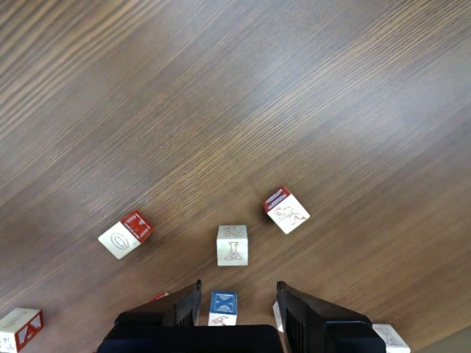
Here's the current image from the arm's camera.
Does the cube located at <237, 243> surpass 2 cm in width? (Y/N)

Y.

